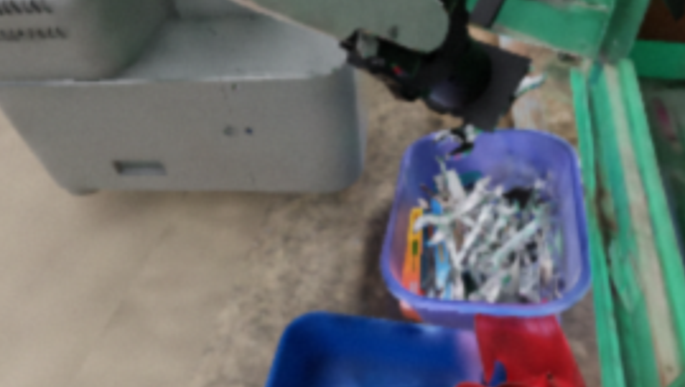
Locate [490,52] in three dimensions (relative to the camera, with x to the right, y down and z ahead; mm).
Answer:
(128, -117, 414)

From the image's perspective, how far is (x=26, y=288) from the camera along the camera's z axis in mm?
705

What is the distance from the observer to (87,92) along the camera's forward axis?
1.988ft

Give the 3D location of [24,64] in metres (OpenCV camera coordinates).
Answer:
(-0.383, -0.154, 0.594)

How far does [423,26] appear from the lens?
11.49 inches

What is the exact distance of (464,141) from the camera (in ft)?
1.557

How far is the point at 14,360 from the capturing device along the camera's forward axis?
62.2 cm

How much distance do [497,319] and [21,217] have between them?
77.9 centimetres

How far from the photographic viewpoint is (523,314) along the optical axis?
18.72 inches

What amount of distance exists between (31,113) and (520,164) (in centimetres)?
67.4

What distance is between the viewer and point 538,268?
583 millimetres

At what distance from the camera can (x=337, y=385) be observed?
551 mm

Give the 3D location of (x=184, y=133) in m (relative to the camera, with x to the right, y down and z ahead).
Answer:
(-0.202, -0.075, 0.636)

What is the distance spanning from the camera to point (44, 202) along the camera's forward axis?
0.837 m

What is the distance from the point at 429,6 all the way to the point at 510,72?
144 millimetres

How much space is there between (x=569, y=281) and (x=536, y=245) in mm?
92

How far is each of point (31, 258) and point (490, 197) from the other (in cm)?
69.6
